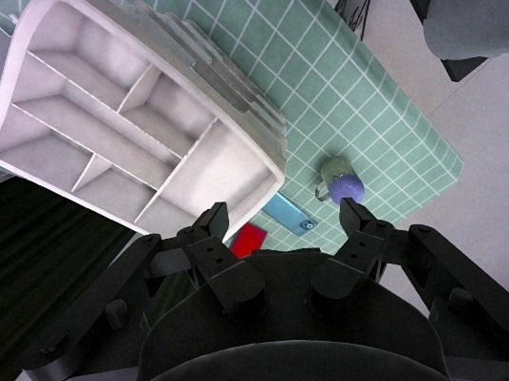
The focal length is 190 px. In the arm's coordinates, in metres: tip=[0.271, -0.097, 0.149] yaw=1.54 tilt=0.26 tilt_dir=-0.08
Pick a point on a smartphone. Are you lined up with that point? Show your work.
Smartphone: at (300, 222)
Where the gripper would land: (282, 141)
Error right in the image ~ 0.042 m
Error up in the image ~ -0.274 m
Image right, in the arm's axes = (cos(yaw), sin(yaw)) = (cos(1.54), sin(1.54)) = (0.031, 1.000)
Image up, in the arm's axes = (-sin(yaw), cos(yaw)) = (-1.000, 0.031)
Move = error right * image right + error up * image up = 0.042 * (0.031, 1.000) + (-0.274) * (-1.000, 0.031) = (0.275, 0.034) m
Goal = tip + move = (0.271, -0.097) + (0.275, 0.034) = (0.546, -0.063) m
Distance to move = sqrt(0.275**2 + 0.034**2) = 0.277 m
Lined up (within 0.02 m)? 0.277 >= 0.02, so no
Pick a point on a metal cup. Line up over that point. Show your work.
Metal cup: at (339, 162)
Where the gripper would land: (282, 141)
Error right in the image ~ 0.116 m
Error up in the image ~ -0.086 m
Image right, in the arm's axes = (cos(yaw), sin(yaw)) = (cos(1.54), sin(1.54)) = (0.031, 1.000)
Image up, in the arm's axes = (-sin(yaw), cos(yaw)) = (-1.000, 0.031)
Move = error right * image right + error up * image up = 0.116 * (0.031, 1.000) + (-0.086) * (-1.000, 0.031) = (0.090, 0.113) m
Goal = tip + move = (0.271, -0.097) + (0.090, 0.113) = (0.361, 0.016) m
Distance to move = sqrt(0.090**2 + 0.113**2) = 0.144 m
Lined up to begin with (within 0.02 m)? 0.144 >= 0.02, so no
